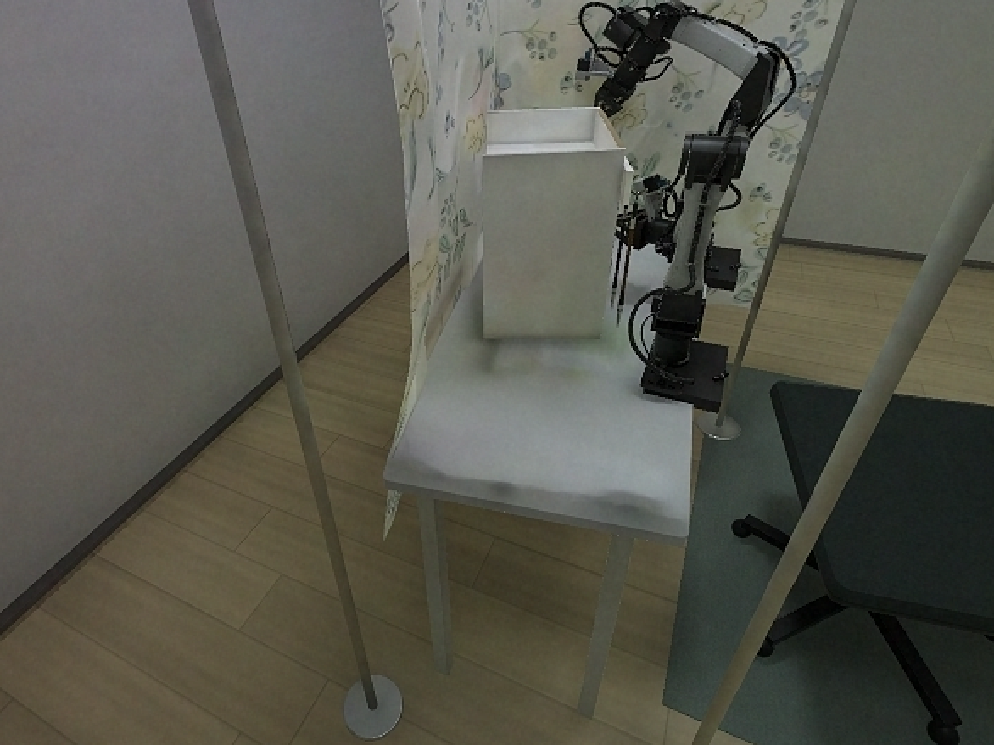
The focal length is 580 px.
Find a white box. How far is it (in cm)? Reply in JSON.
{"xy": [565, 179], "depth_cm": 101.8}
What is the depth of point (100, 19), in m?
1.425
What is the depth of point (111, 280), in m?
1.601
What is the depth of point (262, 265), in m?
0.666
